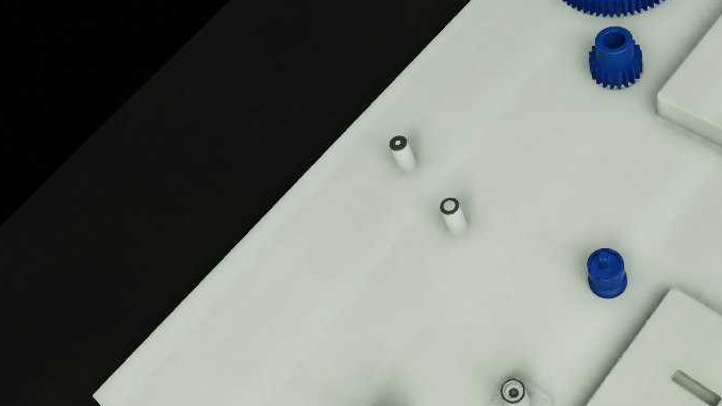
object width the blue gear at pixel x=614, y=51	2.2 centimeters
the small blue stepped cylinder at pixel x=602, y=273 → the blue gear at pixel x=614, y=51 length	9.8 centimeters
